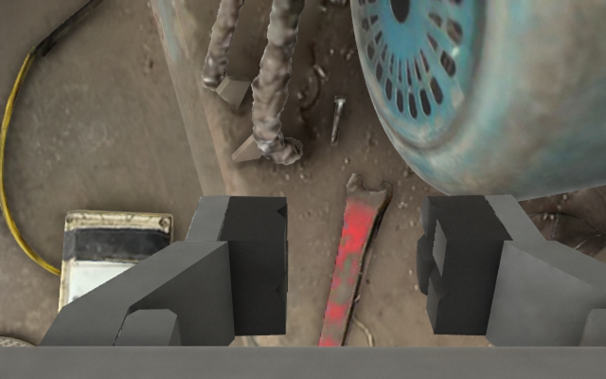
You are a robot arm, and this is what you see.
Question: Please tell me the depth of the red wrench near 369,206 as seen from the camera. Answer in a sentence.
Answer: The estimated depth of the red wrench near 369,206 from the camera is 41.4 centimetres.

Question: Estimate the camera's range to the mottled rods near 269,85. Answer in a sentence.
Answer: The camera depth at the mottled rods near 269,85 is 33.8 centimetres.

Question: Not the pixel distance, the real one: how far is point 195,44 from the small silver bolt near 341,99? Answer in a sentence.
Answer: The 3D distance between point 195,44 and the small silver bolt near 341,99 comes to 11.1 centimetres.

